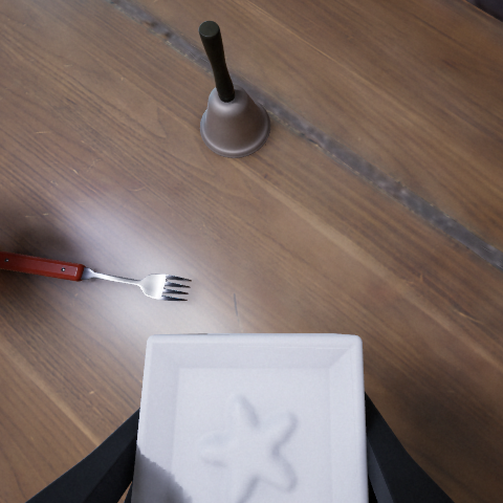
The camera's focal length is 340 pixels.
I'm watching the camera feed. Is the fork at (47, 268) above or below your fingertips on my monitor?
Above
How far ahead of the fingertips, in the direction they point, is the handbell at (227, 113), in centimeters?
27.6 centimeters
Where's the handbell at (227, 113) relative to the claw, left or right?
Left
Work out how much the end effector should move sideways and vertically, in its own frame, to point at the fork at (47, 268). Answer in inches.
9.0 inches left; 3.0 inches down
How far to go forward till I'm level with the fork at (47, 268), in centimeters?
20.5 centimeters
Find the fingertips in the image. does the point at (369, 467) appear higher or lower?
Lower
